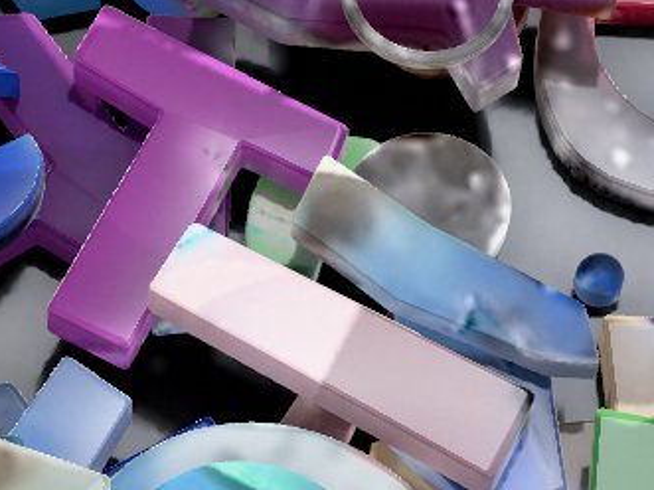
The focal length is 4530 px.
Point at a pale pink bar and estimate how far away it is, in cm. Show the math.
Position in the image: (222, 309)
Edges: (160, 269), (515, 447)
Apparent size = √((515 − 160)² + (447 − 269)²) = 397 px
True size ≈ 5.4 cm
Distance = focal length × true size ÷ apparent size = 4530 × 5.4 ÷ 397 = 61.6 cm
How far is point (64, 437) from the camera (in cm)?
62.5
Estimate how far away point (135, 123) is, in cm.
65.5
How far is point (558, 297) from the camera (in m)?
0.63
